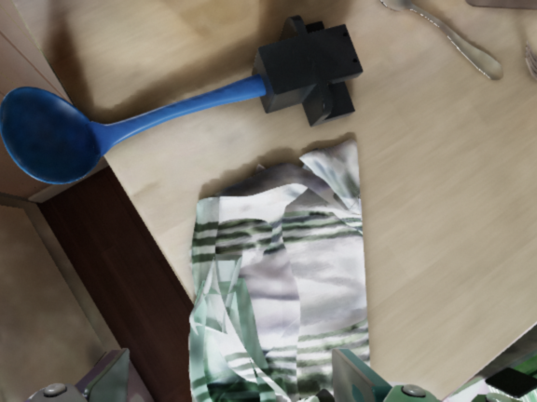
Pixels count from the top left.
**Distance from the end of the fingers to the metal spoon near (483, 62), please. In cm, please. Roughly is fine.**
The gap is 41 centimeters.

**How much should the claw move across and up or down to aim at point (60, 171) in cm? Roughly is fine.**
Move the gripper 15 centimeters to the left and 12 centimeters up.

**Before grasping point (392, 161), does the gripper need to go left?**
No

**Point (365, 14) closer than 70 centimeters to the fingertips?**
Yes

**After a 8 centimeters push forward along its pointing axis, is the end effector still shy of point (60, 171)?**
Yes

**Would moving the gripper 30 centimeters in its pointing direction leave it still before point (392, 161)?**
No

